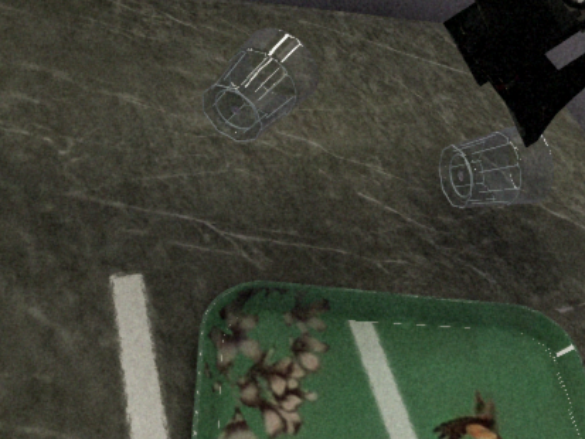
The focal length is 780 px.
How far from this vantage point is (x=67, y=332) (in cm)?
58.0

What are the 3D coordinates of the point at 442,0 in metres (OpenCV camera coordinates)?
(0.209, -0.307, 1.055)

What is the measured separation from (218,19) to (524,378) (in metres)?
0.52

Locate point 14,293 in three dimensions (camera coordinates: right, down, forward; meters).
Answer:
(-0.185, 0.049, 0.592)

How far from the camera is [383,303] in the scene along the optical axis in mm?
637

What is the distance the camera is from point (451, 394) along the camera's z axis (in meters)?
0.60

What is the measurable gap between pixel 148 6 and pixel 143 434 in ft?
1.64

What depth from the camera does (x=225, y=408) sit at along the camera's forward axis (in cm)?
55.8

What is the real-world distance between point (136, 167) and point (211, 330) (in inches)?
7.24

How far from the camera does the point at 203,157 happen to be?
0.73m

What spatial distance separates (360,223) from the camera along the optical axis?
0.72 meters

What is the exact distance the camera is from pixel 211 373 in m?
0.57

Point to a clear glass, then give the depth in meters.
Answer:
[472, 170], 0.715 meters

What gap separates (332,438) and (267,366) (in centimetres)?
7.0

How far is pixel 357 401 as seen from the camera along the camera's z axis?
581 mm
